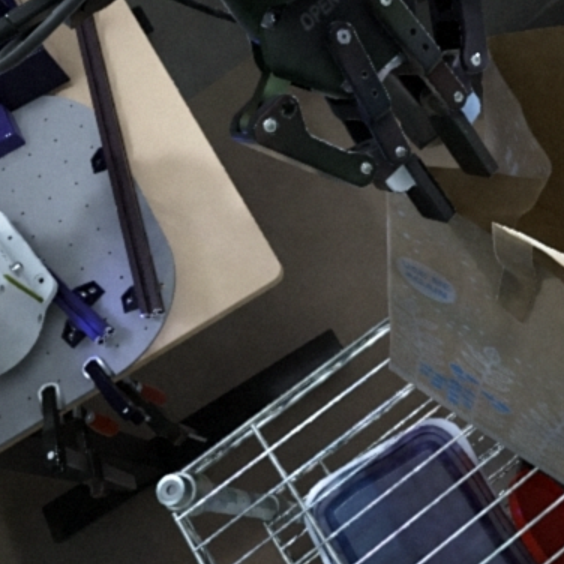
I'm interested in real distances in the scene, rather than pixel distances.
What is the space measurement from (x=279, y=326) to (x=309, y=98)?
0.581m

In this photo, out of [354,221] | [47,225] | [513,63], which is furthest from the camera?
[354,221]

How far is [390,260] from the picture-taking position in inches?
20.00

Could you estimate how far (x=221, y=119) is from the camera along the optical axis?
2014mm

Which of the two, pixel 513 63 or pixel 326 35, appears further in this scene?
pixel 513 63

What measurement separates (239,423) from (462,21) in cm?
142.1

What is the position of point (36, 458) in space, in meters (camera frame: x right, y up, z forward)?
(-0.356, -0.255, 1.289)

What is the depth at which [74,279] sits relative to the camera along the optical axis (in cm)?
110.1

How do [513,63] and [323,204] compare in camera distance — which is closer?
[513,63]

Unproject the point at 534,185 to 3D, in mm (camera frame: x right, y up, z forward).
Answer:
(132, 50, 406)

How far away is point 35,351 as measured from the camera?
1.081 meters

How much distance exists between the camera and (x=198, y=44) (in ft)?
6.897

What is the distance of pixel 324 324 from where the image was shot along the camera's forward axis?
1790mm

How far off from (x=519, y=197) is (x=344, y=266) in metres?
1.395

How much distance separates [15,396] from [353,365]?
832 mm

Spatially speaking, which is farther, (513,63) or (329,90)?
(513,63)

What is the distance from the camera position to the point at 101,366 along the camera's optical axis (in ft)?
3.414

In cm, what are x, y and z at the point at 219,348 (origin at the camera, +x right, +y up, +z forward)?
(-13.2, -14.2, 182.9)

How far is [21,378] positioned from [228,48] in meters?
1.250

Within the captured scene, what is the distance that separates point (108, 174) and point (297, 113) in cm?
83.4

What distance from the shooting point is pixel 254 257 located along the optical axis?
106.2cm

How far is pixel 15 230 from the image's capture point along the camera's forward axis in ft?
3.623

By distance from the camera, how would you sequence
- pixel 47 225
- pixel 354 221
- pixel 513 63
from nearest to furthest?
pixel 513 63 → pixel 47 225 → pixel 354 221
